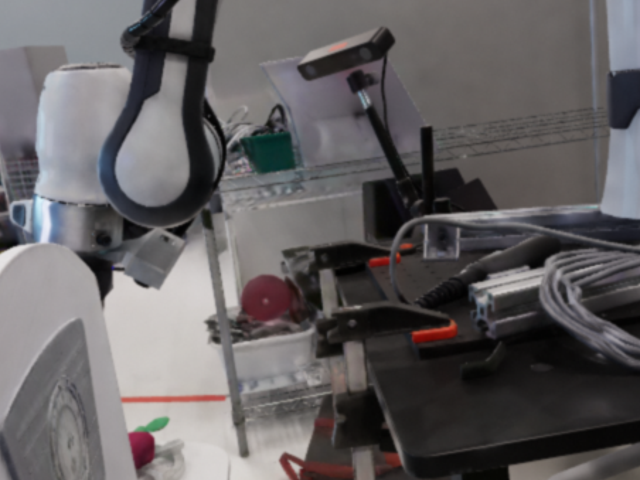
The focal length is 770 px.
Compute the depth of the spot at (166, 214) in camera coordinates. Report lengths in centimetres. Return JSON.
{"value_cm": 66.6}
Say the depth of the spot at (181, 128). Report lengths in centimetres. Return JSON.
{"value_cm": 65.4}
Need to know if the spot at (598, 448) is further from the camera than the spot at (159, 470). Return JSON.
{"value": false}
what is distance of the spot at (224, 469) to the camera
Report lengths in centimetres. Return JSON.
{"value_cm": 101.3}
